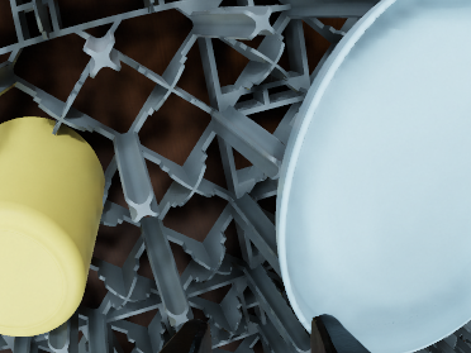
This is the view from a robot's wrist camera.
Q1. wrist view, fingers at the light blue plate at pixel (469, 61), up or down?
A1. Up.

Q2. Sideways move to line up with the yellow cup, please. (Unit: centimeters)
A2. Left 7.9 centimetres.

Q3. What advance is still needed to bring the fingertips level with the light blue plate, in centimeters?
A3. 10.0 centimetres.

Q4. Give me the side offset to the light blue plate, measured from the fingertips. (Unit: centimeters)
A4. Right 9.8 centimetres.

Q5. tool tip to pixel (89, 30), in tool frame
(Unit: centimeters)
A5. Left 8.5 centimetres; up 6.5 centimetres; forward 13.9 centimetres.

Q6. Per the end effector's camera, does it need to go up or down to point at pixel (118, 44)?
A6. Up.

